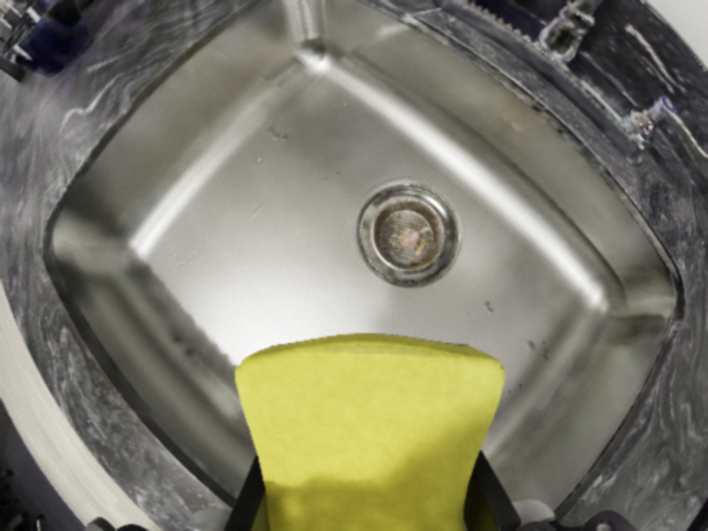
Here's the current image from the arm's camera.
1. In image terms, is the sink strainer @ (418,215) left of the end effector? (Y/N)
N
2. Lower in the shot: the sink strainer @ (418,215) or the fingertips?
the fingertips
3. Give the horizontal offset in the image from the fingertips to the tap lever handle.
238 mm to the right
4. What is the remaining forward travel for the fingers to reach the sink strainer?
270 mm
